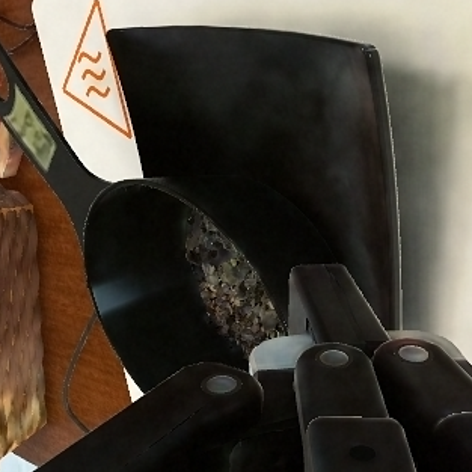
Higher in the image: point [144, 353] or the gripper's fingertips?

In the image, the gripper's fingertips appear higher than point [144, 353].

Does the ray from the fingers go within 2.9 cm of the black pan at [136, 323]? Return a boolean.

false

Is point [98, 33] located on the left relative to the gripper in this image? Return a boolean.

true

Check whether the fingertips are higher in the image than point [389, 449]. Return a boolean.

True.

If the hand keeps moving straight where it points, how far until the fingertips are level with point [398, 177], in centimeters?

6.9 cm ahead.

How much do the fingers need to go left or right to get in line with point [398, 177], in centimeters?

Roughly 3.8 cm to the right for point [398, 177].

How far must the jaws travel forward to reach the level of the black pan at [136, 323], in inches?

3.8 in from the fingertips.

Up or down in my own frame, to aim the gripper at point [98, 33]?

For pointing at point [98, 33], the required vertical shift in the tool frame is up.

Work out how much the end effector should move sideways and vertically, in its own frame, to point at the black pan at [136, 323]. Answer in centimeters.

The gripper should go 3.8 cm to the left and 5.3 cm down.

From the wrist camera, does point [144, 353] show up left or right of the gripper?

Left for point [144, 353].

